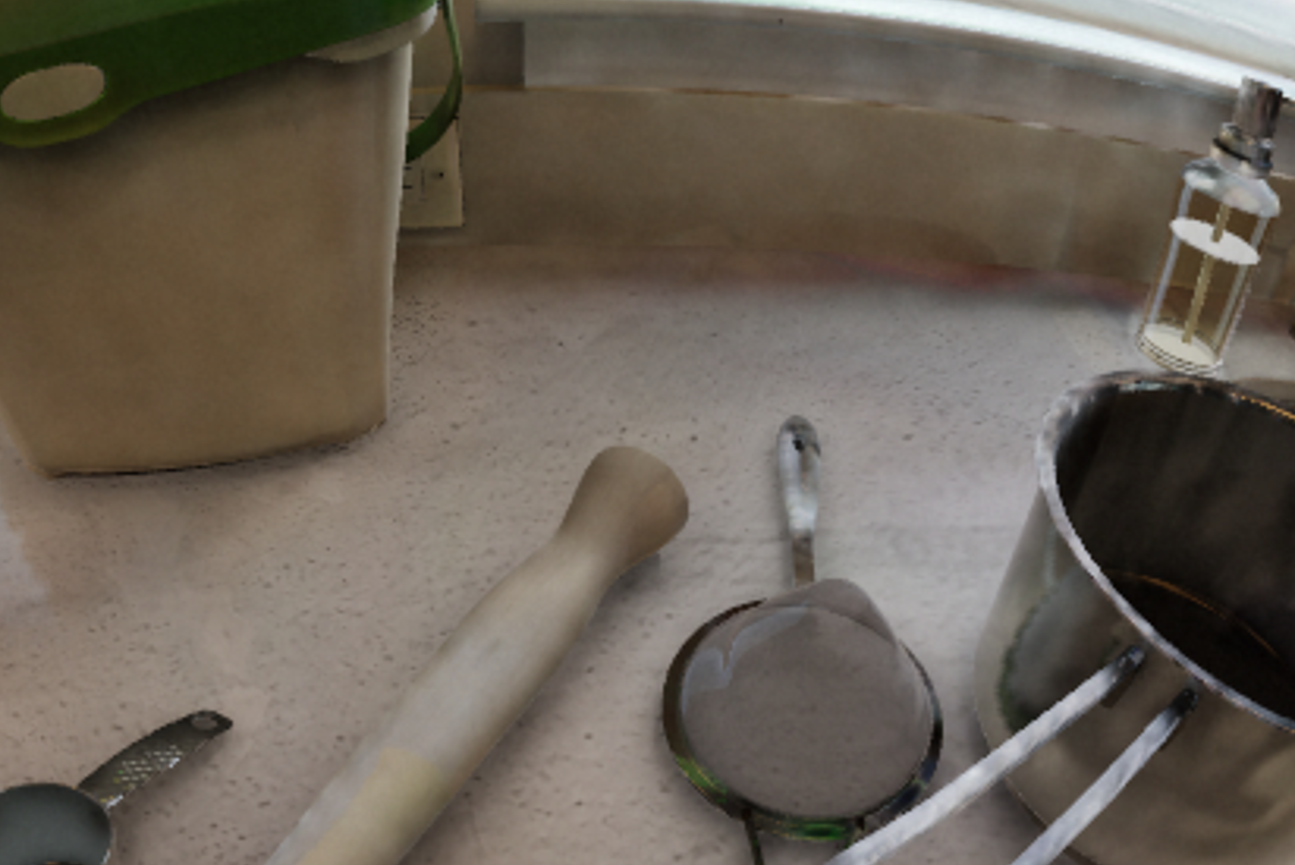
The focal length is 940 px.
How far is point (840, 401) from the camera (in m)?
0.47
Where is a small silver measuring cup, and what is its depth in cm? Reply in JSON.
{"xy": [20, 847], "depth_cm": 24.4}
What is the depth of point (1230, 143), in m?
0.43
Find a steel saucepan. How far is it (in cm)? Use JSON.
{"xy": [1268, 555], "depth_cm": 33.1}
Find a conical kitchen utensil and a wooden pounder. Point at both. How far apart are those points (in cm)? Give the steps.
Conical kitchen utensil: at (793, 731), depth ≈ 27.5 cm
Wooden pounder: at (617, 498), depth ≈ 34.2 cm
Offset in the image plane ≈ 9.2 cm
Depth offset = 34.2 - 27.5 = 6.7 cm
Straight-line distance = √(offset in the image plane² + depth offset²) = √(9.2² + 6.7²) = 11.4 cm
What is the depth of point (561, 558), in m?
0.32
